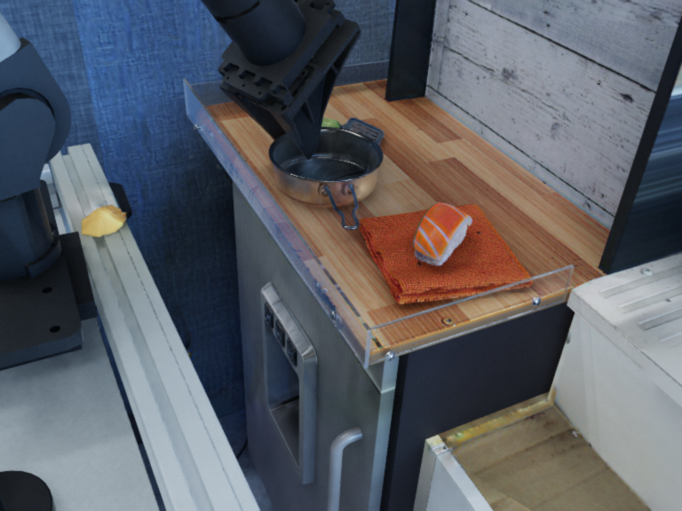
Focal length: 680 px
Give me the depth of the silver pot at (349, 170). Measure in millimeters.
620
How much distance separates the camera from point (14, 499), in millimeters?
374
Looking from the camera, how much further away is point (394, 210) than point (31, 85), in millimeters?
180
Please report the distance between the lens and point (344, 489). Measure in millimeters.
616
